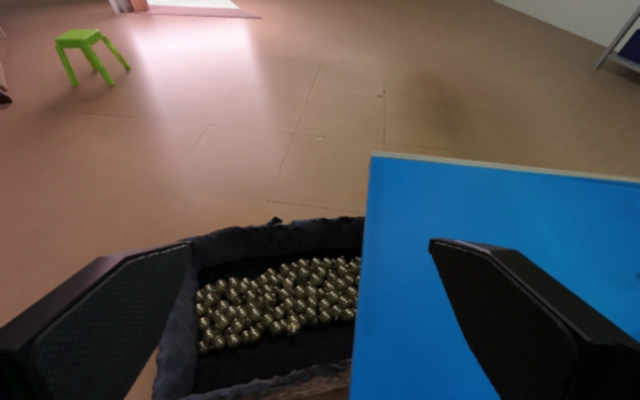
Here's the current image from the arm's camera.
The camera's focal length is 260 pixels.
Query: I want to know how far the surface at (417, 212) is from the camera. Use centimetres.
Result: 22.0 cm
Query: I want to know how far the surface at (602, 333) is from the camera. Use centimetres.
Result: 4.0 cm
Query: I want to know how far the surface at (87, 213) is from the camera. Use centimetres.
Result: 115.6 cm
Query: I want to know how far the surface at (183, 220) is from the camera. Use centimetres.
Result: 112.8 cm
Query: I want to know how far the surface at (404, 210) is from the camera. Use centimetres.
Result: 22.1 cm
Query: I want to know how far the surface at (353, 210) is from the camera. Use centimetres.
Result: 115.7 cm
